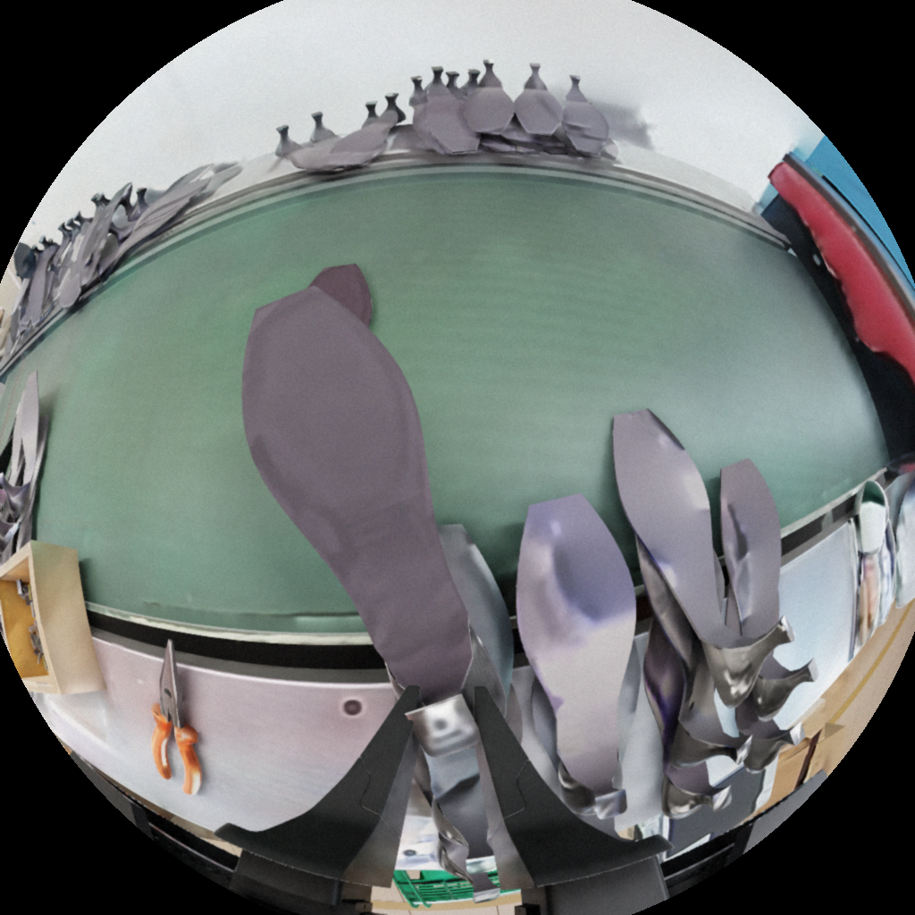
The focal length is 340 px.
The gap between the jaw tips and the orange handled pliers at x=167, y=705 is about 24.9 cm.
